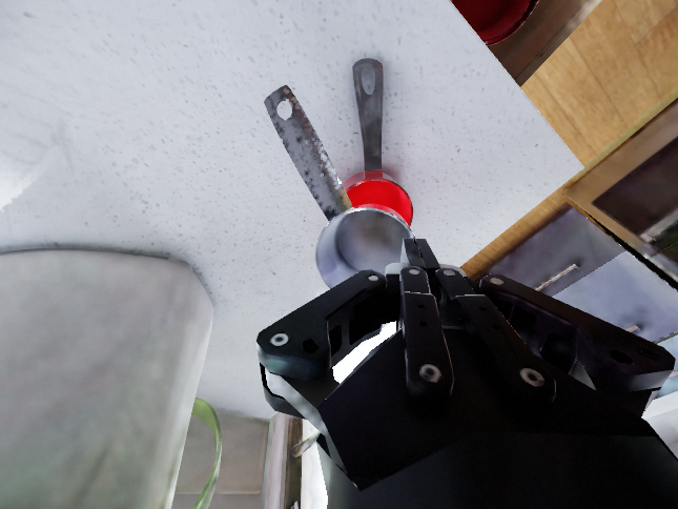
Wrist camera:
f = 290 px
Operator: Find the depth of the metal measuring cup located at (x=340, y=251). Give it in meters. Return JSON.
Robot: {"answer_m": 0.202}
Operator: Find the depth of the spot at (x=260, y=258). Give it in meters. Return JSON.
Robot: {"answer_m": 0.291}
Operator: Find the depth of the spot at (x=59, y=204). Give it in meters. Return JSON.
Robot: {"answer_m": 0.240}
